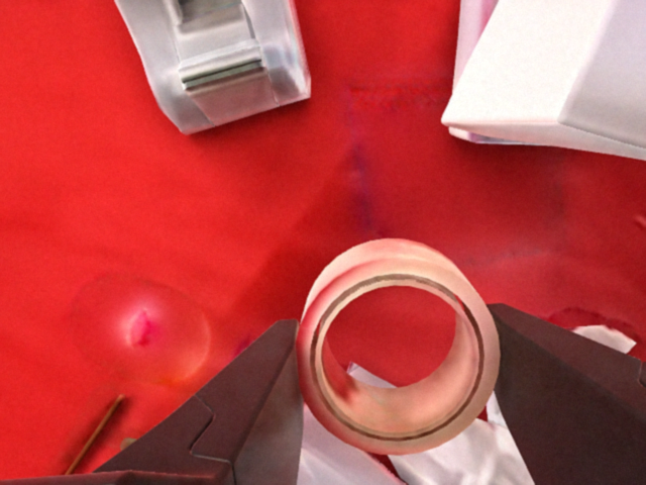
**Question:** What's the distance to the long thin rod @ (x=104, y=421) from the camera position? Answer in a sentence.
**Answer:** The long thin rod @ (x=104, y=421) has a depth from the camera of 21.8 centimeters.

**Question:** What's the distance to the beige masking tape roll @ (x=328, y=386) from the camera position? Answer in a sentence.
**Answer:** The beige masking tape roll @ (x=328, y=386) has a depth from the camera of 10.0 centimeters.

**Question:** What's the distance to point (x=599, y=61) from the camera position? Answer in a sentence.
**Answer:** Point (x=599, y=61) has a depth from the camera of 11.2 centimeters.

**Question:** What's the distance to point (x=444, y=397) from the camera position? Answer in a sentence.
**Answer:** Point (x=444, y=397) has a depth from the camera of 10.3 centimeters.

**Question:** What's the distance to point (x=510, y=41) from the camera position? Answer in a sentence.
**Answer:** Point (x=510, y=41) has a depth from the camera of 14.0 centimeters.

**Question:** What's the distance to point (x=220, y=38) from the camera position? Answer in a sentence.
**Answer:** Point (x=220, y=38) has a depth from the camera of 17.0 centimeters.

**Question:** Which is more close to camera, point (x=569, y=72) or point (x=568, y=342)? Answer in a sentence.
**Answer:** Comparing how far point (x=569, y=72) and point (x=568, y=342) are from the camera, the nearer is point (x=568, y=342).

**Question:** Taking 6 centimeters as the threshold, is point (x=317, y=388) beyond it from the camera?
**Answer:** Yes.

